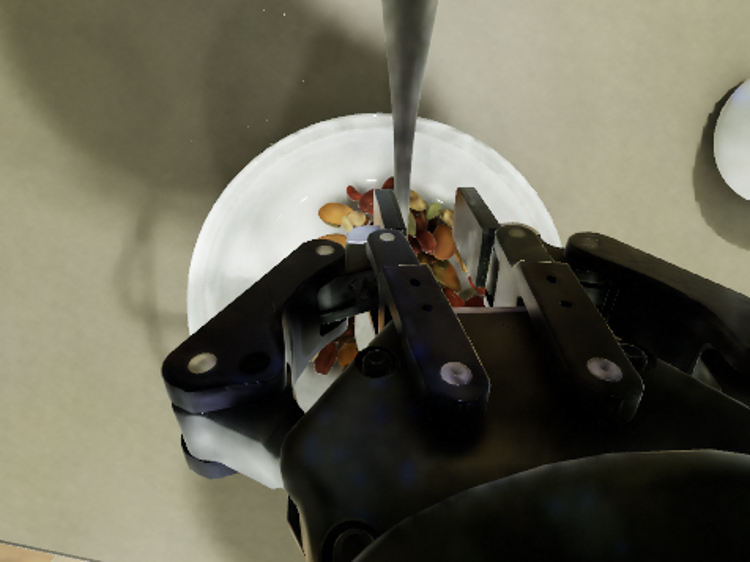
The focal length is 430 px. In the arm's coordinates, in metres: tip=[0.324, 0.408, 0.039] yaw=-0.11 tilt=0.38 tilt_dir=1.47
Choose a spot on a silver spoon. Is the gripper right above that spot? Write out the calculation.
Silver spoon: at (415, 16)
Going straight down, the gripper lands at: (401, 203)
Error right in the image ≈ -0.004 m
Error up in the image ≈ 0.070 m
Image right, in the arm's axes = (cos(yaw), sin(yaw)) = (cos(-0.11), sin(-0.11)) = (0.994, -0.110)
Image up, in the arm's axes = (-sin(yaw), cos(yaw)) = (0.110, 0.994)
Move = error right × image right + error up × image up = -0.004 × (0.994, -0.110) + 0.070 × (0.110, 0.994) = (0.004, 0.070) m
New position = tip + move = (0.324, 0.408) + (0.004, 0.070) = (0.328, 0.478) m
Length of the move = √(0.004² + 0.070²) = 0.070 m
Lined up (within 0.02 m)? 0.070 ≥ 0.02, so no
